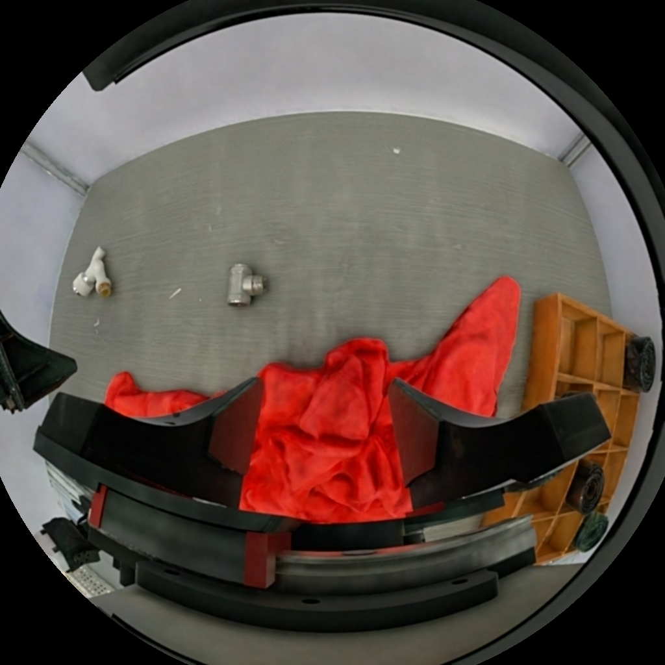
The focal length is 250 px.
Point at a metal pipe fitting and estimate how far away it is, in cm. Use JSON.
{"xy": [238, 289], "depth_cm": 24.2}
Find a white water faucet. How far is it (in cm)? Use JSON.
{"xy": [102, 286], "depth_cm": 26.3}
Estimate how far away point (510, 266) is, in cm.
24.9
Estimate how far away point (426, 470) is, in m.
0.083
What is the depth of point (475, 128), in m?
0.280
